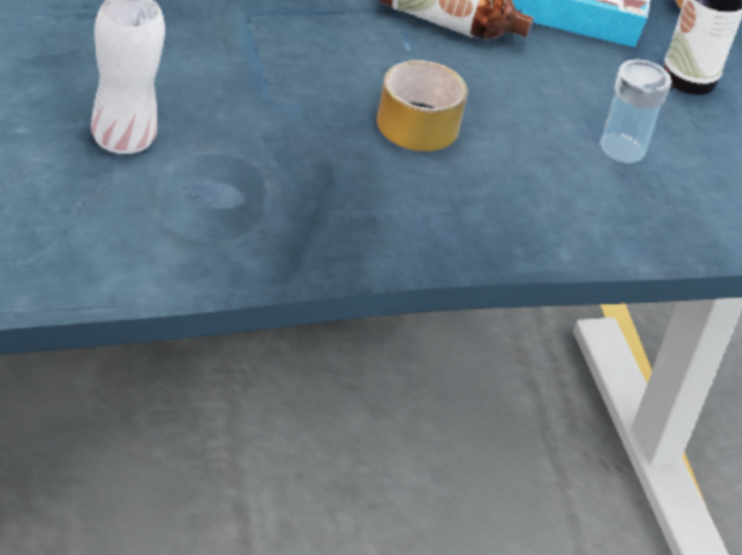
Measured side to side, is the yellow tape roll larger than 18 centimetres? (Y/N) N
